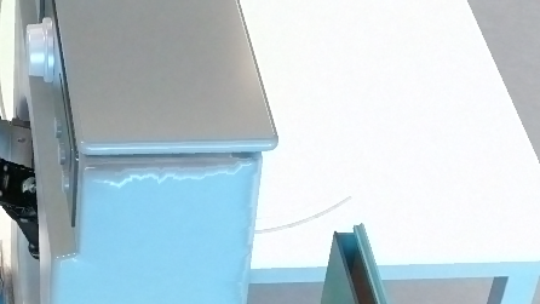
Query: Need depth of the washing machine dial from the camera. Report lengths in metres. Roughly is fine.
Result: 1.3
Query: Quick check: the washing machine dial wider than 0.04 meters? True or false?
Result: False
